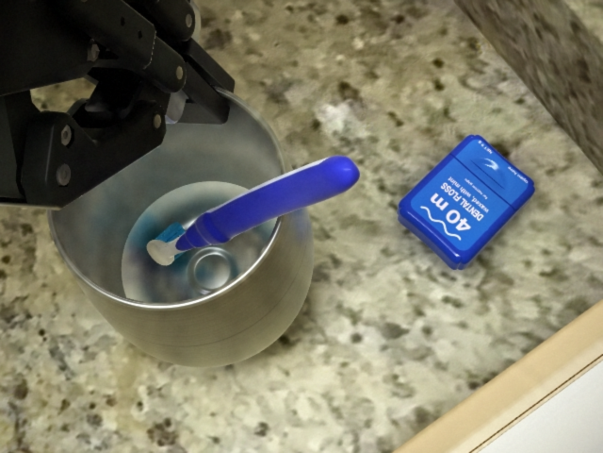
Input: Estimate the camera's range to the blue floss box located at (473, 218).
Output: Approximately 41.6 cm.
Input: Please report the distance between the lens and the spot at (432, 209).
Output: It's 41.8 cm away.
Input: is the spot at (173, 29) nearer to camera compared to the toothbrush located at (174, 241)
True or false?
Output: true
Input: What's the depth of the spot at (57, 97) in this frame?
Output: 45.7 cm or so.
Input: What's the camera's distance to the spot at (141, 282)?
Output: About 39.5 cm.
Input: closer one? the spot at (106, 77) / the spot at (152, 387)
Output: Looks like the spot at (106, 77).
